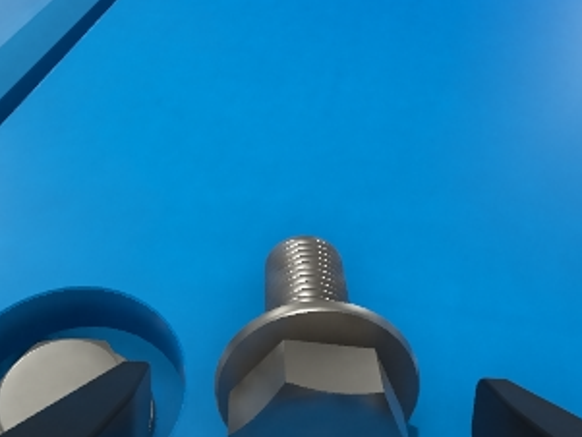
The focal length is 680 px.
Q: Tell me how far into the scene the spot at (118, 20) sits, measured from the camera. Spell it out.
A: two hundred twenty-one millimetres
Q: Tell me how far into the scene the silver bolt @ (329, 420) sits, measured from the camera. Spell it out.
A: ninety-nine millimetres
Q: Tell me how far into the scene the spot at (383, 41) sits, measured from the camera. Spell it out.
A: two hundred nineteen millimetres
